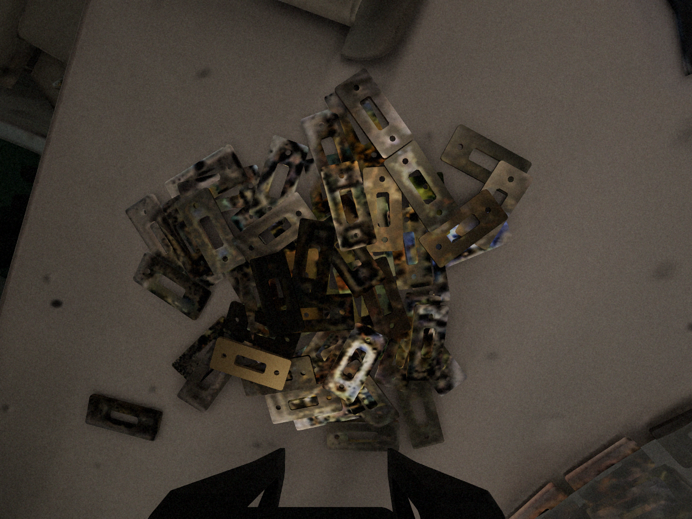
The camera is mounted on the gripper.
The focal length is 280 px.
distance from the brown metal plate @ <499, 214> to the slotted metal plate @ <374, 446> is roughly 15.9 cm
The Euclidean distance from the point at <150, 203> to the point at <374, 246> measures 12.9 cm.
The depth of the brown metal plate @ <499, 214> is 15.1 cm.
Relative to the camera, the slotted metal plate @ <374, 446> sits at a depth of 17.6 cm.
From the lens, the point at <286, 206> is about 15.2 cm away.
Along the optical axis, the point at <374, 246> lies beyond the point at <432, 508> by 7.2 cm.
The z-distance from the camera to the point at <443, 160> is 15.3 cm.
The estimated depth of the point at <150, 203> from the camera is 15.6 cm.
